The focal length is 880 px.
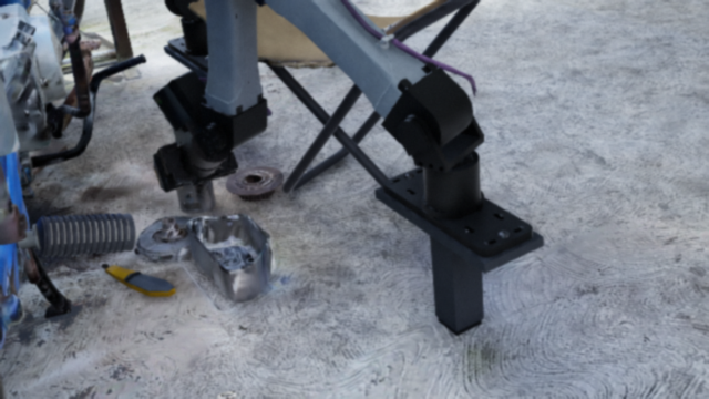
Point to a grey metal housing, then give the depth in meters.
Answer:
(249, 249), 1.270 meters

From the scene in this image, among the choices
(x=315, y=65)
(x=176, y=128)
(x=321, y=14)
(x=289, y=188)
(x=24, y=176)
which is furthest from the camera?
(x=289, y=188)

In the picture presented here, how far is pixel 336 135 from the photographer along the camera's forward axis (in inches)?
49.71

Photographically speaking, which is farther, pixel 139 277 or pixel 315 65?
pixel 139 277

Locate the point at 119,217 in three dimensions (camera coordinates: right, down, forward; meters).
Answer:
(-0.230, 0.018, 0.863)

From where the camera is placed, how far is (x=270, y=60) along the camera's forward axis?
1.173 m

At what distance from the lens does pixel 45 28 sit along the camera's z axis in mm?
1138

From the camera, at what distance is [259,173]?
4.684 ft

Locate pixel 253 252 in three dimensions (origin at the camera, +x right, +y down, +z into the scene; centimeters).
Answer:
(-14.5, 7.5, 126.4)

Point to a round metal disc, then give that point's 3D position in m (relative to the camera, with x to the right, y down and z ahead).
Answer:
(250,186), at (-0.164, -0.020, 1.395)

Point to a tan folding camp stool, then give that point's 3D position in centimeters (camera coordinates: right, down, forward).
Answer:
[293,43], at (-8.6, -21.8, 123.9)

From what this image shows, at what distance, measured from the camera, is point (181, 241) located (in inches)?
50.94

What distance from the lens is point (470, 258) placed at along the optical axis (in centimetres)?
93.0

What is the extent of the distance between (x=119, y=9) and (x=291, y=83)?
894 mm

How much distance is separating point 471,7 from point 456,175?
1.234 feet

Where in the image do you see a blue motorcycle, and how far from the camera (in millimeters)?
(37, 59), 1126 millimeters

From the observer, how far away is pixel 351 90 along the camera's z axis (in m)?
1.159

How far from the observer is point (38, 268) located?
1.130 m

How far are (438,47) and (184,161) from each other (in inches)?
15.93

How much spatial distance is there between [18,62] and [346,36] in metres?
0.403

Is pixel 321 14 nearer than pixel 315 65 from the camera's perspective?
Yes
